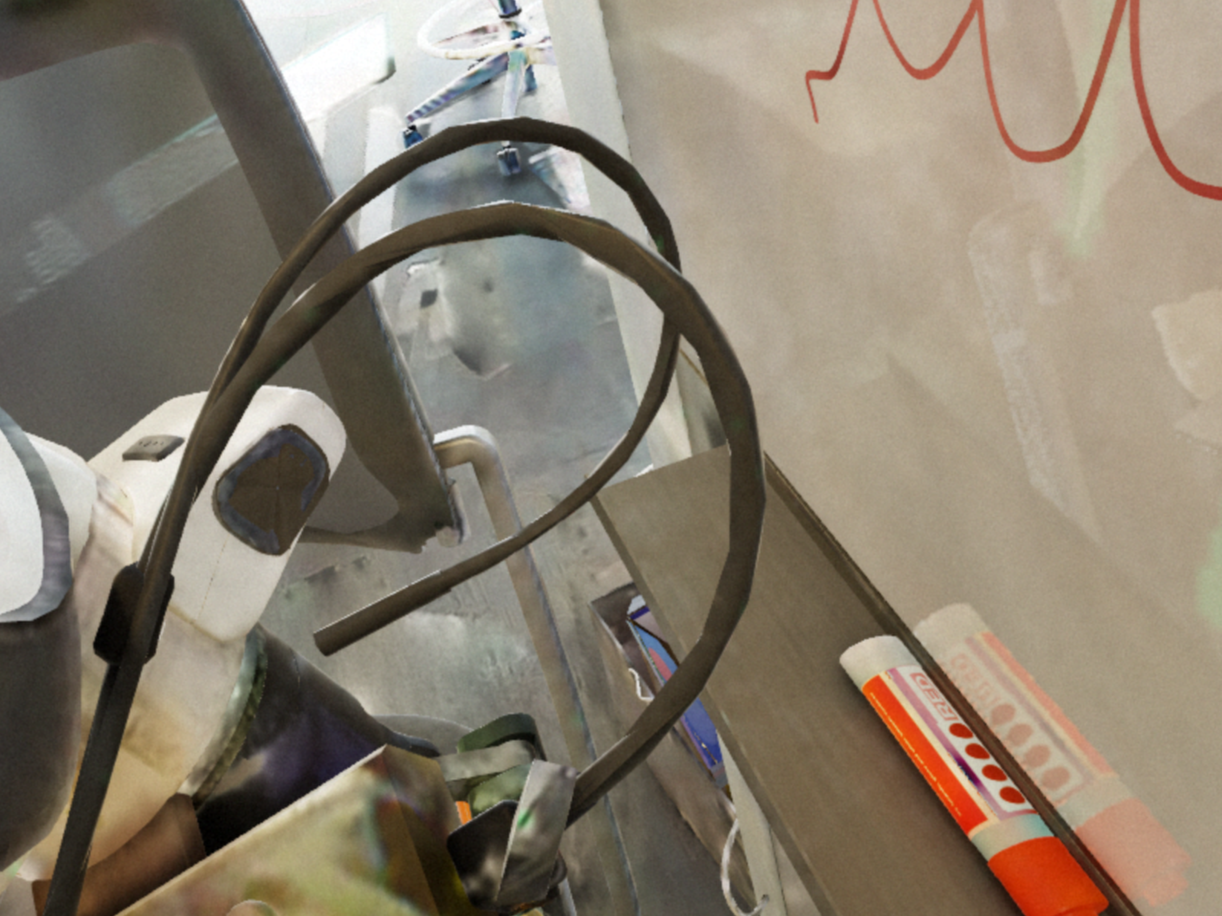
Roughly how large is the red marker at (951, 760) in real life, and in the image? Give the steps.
True size ≈ 9.4 cm
Opposite edges: (858, 642), (1017, 843)
Size in the image = √((1017 − 858)² + (843 − 642)²) = 256 px
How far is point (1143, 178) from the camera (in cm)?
20.8
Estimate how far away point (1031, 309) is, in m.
0.260
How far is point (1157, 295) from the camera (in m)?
0.217
